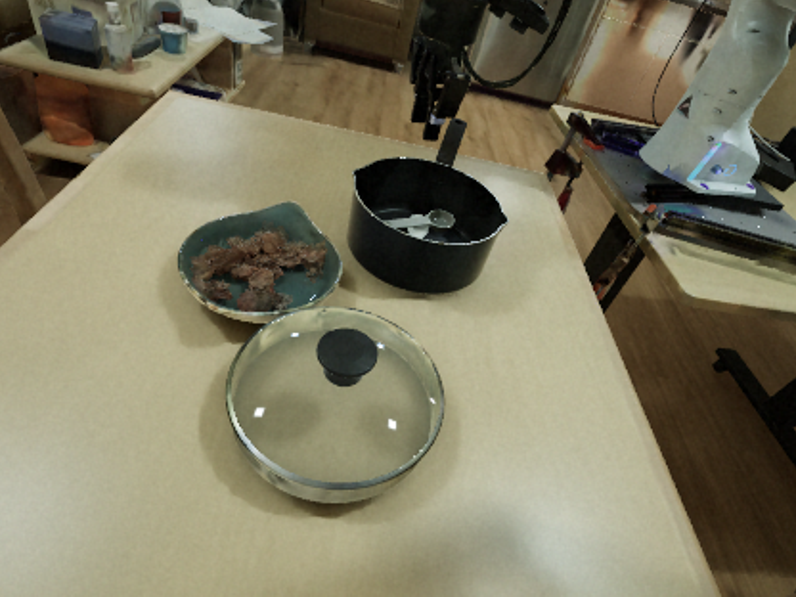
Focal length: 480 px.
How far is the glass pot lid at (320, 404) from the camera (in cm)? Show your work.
Real size ~ 19.6 cm
Endpoints: (225, 404), (443, 404)
Size in pixels = 443 - 225 = 218 px
Distance = focal length * real size / size in pixels = 480 * 19.6 / 218 = 43.2 cm
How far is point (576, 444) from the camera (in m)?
0.501
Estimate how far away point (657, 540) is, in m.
0.442
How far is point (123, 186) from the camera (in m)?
0.647
